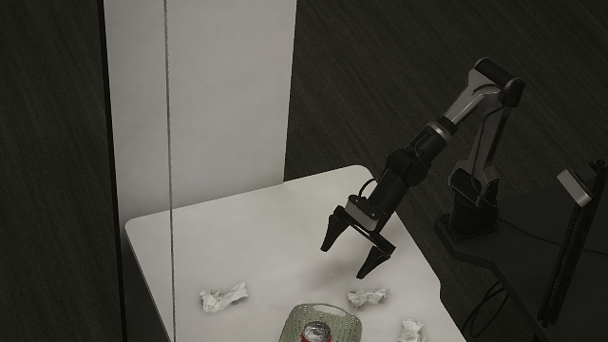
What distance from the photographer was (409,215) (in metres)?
3.590

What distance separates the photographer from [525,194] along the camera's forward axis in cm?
258.3

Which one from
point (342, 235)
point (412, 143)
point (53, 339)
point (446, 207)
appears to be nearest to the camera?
point (412, 143)

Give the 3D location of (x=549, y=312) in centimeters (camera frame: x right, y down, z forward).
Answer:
(50.0, 28.7, 226.2)

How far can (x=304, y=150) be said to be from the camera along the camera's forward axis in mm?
3779

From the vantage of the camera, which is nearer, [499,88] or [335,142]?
[499,88]

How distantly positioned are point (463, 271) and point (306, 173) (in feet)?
2.067

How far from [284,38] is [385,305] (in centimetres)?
59.7

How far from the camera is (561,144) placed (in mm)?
3890

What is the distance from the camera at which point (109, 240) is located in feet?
11.230

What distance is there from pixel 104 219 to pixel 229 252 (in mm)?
1163

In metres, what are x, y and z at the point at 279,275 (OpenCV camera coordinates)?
(-0.052, 0.225, 2.379)

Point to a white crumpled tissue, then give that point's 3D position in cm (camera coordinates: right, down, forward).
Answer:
[236,292], at (-14.2, 25.3, 231.5)

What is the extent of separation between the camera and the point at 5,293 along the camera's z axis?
3248mm

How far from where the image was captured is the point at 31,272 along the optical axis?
3312 mm

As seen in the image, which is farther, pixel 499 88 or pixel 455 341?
pixel 455 341

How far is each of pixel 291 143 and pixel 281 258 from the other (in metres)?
1.413

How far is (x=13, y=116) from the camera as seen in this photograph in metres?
3.805
